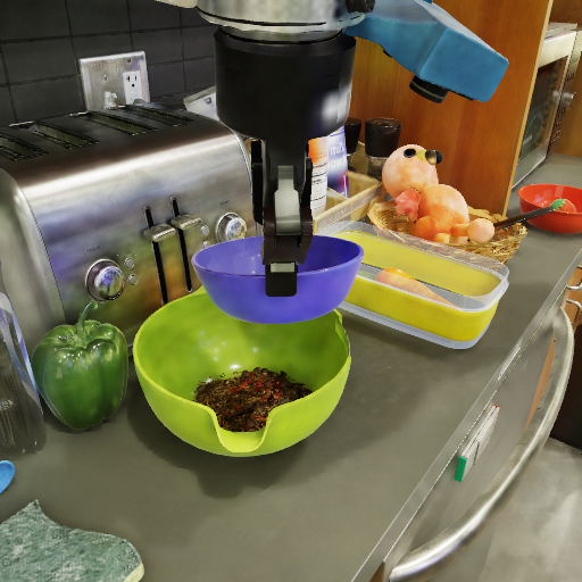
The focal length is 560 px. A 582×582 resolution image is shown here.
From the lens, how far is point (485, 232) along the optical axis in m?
0.696

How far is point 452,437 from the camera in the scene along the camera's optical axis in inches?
20.53

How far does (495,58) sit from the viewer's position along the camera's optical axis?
0.259 m

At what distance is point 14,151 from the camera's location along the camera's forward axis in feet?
1.957

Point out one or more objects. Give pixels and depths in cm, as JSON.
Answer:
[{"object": "green bell pepper", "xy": [84, 362], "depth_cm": 47.5}, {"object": "green bowl", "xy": [173, 332], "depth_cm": 54.4}, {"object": "pink plush toy", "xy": [448, 219], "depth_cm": 77.0}]

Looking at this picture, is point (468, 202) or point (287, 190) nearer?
point (287, 190)

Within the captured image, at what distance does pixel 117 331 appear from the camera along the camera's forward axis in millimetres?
514

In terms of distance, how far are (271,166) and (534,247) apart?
70.2 cm

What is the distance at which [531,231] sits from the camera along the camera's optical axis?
939 mm

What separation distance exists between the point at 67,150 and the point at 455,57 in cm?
42.2

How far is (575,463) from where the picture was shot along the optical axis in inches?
64.39

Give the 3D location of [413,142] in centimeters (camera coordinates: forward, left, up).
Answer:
(93.9, -20.3, 24.7)

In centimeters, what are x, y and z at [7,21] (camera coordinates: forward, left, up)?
(67.1, 33.7, 32.1)

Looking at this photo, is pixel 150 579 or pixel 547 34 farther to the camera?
pixel 547 34

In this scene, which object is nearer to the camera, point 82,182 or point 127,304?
point 82,182

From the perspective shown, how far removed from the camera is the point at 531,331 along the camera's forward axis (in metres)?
0.717

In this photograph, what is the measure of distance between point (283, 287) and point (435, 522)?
34.1cm

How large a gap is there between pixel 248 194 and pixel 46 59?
0.323 m
